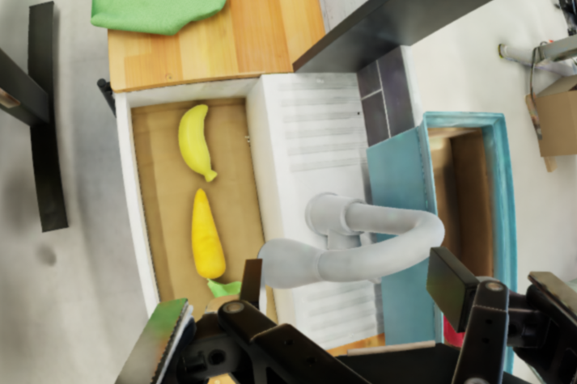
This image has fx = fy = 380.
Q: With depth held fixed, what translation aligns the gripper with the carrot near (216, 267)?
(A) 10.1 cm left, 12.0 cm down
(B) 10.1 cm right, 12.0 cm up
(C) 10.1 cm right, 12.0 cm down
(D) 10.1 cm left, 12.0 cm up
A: A
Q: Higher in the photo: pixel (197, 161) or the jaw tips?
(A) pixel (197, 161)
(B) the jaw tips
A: A
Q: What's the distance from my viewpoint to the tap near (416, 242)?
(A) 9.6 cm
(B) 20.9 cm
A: B
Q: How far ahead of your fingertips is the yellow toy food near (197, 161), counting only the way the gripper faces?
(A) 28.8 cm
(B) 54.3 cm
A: A
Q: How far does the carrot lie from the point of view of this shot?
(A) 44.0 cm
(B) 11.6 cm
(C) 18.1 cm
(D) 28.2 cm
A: A
